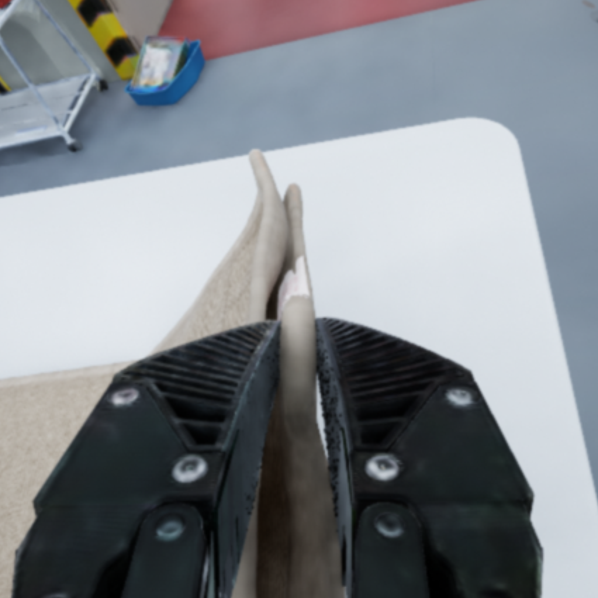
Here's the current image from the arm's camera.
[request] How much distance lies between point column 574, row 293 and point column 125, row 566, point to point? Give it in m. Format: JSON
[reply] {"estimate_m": 1.210}
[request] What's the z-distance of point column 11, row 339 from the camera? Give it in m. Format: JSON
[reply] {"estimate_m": 0.405}
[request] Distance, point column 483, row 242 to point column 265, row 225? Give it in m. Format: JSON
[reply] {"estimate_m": 0.196}
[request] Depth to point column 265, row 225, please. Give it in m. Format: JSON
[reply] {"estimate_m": 0.173}
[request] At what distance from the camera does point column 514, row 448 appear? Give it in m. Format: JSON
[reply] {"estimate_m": 0.259}
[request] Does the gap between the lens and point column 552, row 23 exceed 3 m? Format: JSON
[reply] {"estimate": false}
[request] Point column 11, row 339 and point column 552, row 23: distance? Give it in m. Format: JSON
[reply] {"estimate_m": 1.800}
